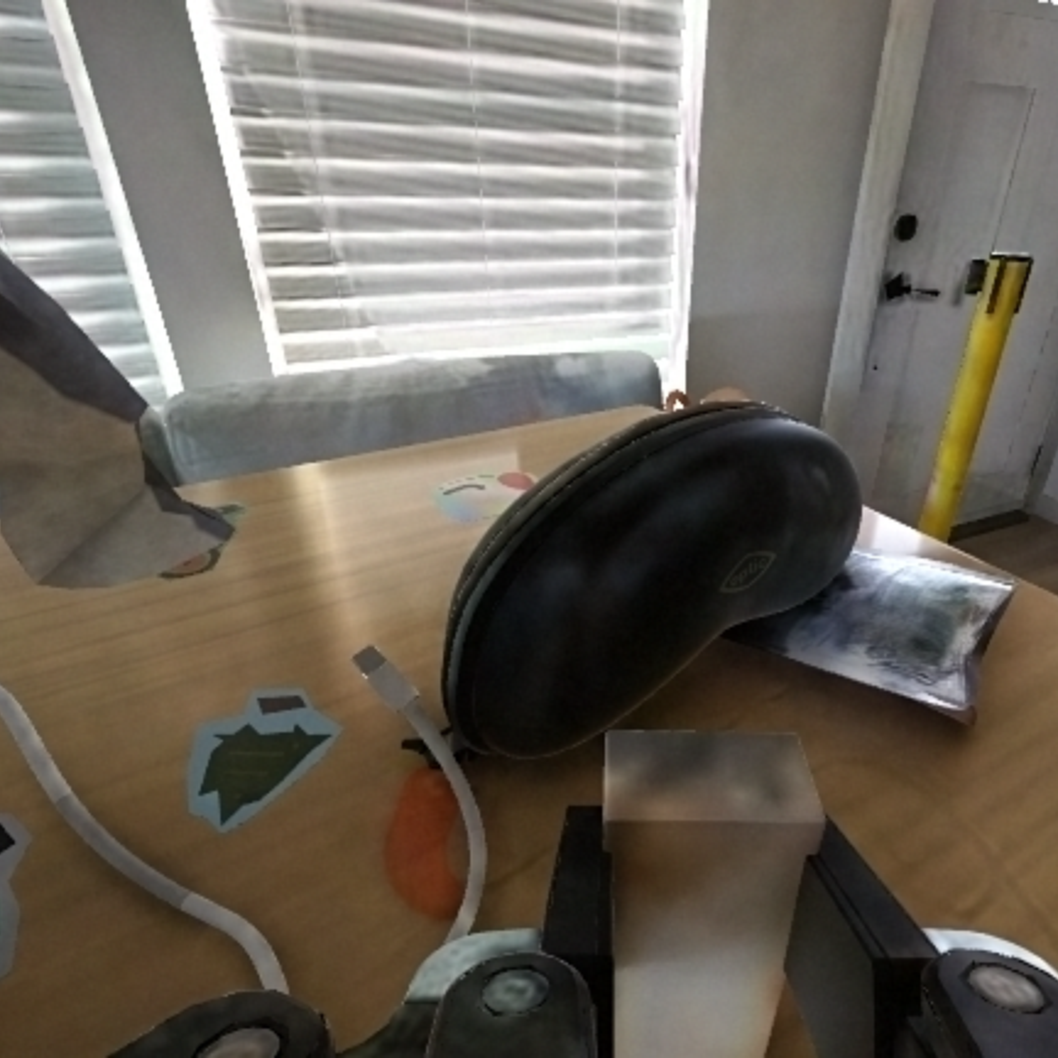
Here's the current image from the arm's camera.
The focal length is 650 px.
required jaw opening for the black case: 6.6 cm.
the black case length estimate: 13.6 cm.
